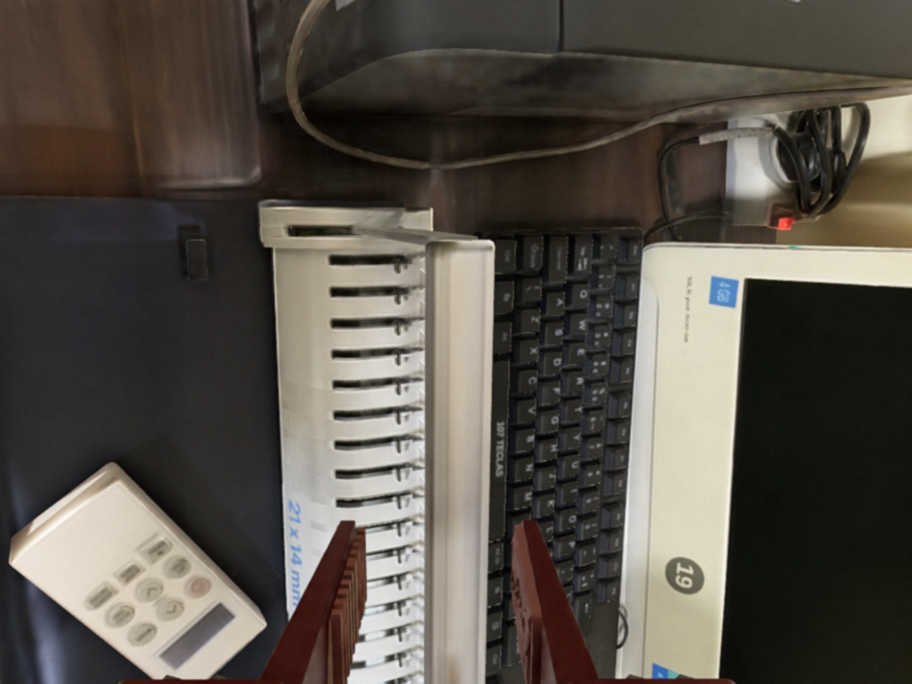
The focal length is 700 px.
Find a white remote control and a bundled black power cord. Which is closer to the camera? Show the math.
White remote control: pixel (149, 592), depth ≈ 31.4 cm
Bundled black power cord: pixel (809, 150), depth ≈ 46.9 cm
Comparison: 31.4 < 46.9
Answer: white remote control
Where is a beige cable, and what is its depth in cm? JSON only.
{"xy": [292, 91], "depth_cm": 27.2}
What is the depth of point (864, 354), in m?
0.39
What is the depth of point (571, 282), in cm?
43.7
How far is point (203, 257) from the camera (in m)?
0.32
